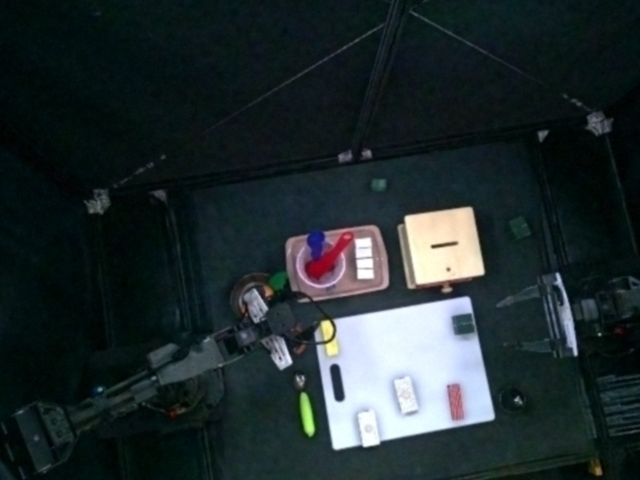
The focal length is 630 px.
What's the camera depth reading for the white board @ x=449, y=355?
1.40 metres

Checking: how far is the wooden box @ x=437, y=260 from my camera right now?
1.33 metres

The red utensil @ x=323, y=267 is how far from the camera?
1.36 metres

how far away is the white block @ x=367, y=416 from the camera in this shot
1.34 metres

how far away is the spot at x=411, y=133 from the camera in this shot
1.40 metres

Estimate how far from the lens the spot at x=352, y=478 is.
1.35 metres

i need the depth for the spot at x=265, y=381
1.38 metres

